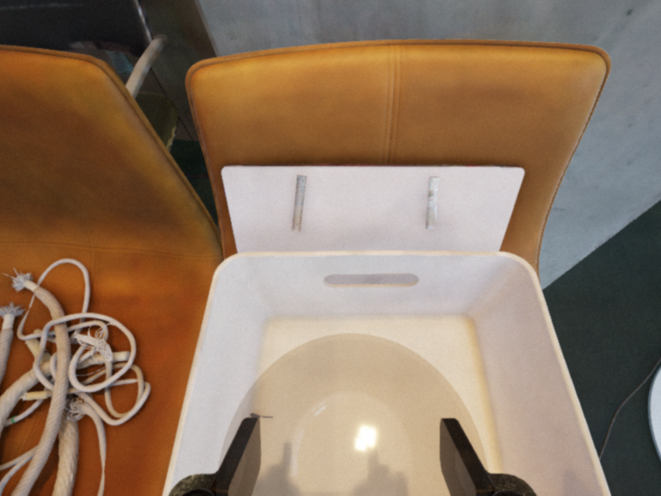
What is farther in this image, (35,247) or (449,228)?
(35,247)

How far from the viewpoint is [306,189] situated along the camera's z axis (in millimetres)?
340

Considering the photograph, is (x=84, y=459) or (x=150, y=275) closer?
(x=84, y=459)

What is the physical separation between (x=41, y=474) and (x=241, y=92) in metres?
0.490

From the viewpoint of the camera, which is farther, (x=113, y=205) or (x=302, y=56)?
(x=113, y=205)

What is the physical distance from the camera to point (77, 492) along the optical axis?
386 millimetres

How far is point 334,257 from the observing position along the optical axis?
31.6 centimetres

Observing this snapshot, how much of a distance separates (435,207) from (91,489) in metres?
0.489

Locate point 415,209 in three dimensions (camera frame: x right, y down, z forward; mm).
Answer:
(91, -41, 349)

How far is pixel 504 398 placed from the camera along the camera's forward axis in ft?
1.110

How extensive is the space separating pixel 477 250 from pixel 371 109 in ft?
0.652

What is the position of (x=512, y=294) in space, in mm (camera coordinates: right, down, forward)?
(182, 46, 325)

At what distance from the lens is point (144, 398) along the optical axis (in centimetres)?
40.9

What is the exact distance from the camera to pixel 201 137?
32.2 centimetres

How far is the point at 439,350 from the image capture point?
411 millimetres

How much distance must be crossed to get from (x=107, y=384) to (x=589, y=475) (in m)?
0.490

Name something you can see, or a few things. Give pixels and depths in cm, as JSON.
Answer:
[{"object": "medium white cord", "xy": [77, 409], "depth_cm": 42.6}]

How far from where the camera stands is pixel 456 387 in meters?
0.388
